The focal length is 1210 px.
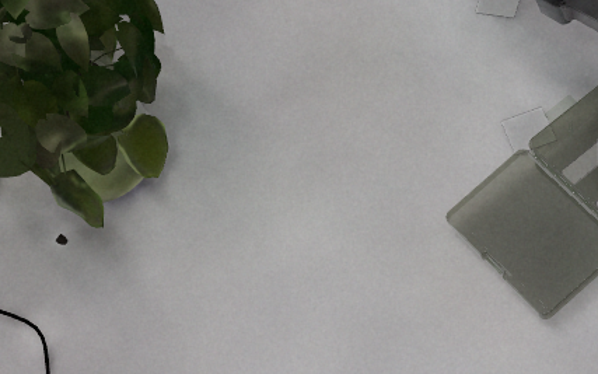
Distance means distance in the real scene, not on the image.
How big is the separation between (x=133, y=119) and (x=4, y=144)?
155 mm

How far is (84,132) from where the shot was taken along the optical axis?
1.221 m

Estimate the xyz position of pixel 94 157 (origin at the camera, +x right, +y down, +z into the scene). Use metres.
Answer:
(-0.213, -0.030, 1.276)

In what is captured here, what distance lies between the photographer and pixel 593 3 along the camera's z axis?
1.060m

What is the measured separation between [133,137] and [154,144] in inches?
1.28

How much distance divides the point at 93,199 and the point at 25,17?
194 mm

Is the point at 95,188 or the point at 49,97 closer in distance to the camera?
the point at 49,97

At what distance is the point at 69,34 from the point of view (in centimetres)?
120.4

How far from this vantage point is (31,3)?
1.218 metres

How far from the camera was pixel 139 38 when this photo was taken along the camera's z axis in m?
1.272

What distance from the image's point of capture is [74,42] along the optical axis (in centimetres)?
120.2

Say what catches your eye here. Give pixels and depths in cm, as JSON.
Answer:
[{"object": "green plant", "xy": [88, 119], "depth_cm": 124.6}, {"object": "small clear panel", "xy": [504, 3], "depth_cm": 141.7}]

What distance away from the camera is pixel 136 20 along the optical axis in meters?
1.295

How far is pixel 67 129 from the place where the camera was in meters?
1.215

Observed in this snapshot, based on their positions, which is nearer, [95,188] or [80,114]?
[80,114]

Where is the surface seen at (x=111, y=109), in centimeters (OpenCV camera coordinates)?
(-19.2, -7.9, 125.5)

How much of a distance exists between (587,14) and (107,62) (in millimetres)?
552
